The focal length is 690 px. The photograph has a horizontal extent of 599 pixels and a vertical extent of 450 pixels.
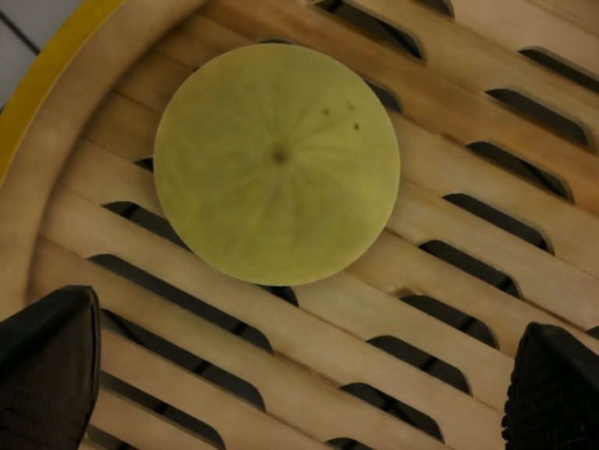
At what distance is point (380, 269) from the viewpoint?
176mm

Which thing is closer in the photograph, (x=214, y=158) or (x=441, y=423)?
(x=214, y=158)

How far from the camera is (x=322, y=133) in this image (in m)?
0.140

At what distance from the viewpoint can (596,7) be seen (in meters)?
0.179

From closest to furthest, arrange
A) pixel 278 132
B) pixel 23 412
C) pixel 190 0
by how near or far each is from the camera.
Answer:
pixel 23 412 < pixel 278 132 < pixel 190 0

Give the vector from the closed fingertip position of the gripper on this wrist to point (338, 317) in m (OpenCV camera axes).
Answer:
(0.009, 0.002, 0.057)

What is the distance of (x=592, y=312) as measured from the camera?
177 mm

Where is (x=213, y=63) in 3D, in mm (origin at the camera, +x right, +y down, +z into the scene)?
(-19, -35, 150)

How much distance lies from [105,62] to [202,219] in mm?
48

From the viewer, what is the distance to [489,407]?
176 millimetres

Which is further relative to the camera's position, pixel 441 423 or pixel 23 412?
pixel 441 423

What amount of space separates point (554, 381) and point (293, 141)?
0.068 metres

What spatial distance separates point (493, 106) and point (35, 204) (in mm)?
118

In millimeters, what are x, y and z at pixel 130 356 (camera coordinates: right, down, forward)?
(-43, 33, 175)

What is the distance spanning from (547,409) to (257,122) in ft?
0.250

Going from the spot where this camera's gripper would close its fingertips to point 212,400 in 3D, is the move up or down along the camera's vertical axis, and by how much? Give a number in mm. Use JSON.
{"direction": "down", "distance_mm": 23}

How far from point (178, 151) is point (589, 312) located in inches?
4.39

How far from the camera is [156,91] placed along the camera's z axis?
0.581 feet

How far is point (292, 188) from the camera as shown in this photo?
139 millimetres

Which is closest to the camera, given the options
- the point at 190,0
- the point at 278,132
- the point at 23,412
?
the point at 23,412

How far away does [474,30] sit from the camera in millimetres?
178

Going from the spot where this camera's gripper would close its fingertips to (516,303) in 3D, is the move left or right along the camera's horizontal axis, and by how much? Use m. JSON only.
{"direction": "right", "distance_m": 0.055}

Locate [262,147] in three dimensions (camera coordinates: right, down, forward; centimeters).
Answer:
(-0.7, -1.6, 13.9)

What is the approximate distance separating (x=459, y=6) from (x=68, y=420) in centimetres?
13.7

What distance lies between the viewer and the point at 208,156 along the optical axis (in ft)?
0.463

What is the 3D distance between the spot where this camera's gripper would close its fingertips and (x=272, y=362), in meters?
0.059

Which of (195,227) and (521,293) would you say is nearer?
(195,227)
